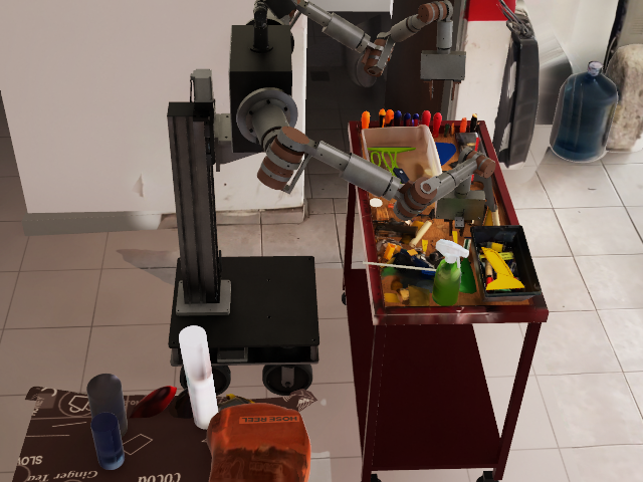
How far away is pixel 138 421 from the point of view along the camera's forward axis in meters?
2.47

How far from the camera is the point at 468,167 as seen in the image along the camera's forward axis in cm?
266.8

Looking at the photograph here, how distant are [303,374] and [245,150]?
40.04 inches

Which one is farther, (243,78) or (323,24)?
(323,24)

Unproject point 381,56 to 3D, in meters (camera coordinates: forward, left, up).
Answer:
(3.135, -0.201, 0.619)

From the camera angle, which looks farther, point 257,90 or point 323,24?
point 323,24

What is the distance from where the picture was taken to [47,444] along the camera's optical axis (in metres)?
2.41

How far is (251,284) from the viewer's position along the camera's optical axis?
344.7cm

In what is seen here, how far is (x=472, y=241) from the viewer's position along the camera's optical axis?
2.82 metres

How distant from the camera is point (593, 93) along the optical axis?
14.977ft

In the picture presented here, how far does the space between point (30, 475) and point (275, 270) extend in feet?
4.55

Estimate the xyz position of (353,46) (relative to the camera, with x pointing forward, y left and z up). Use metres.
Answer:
(3.149, -0.107, 0.656)

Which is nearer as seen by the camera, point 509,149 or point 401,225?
point 401,225

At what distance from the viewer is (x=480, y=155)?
8.841 feet

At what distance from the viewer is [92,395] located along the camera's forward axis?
2.30 meters

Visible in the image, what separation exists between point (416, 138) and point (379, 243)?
22.74 inches

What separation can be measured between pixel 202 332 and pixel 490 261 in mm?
969
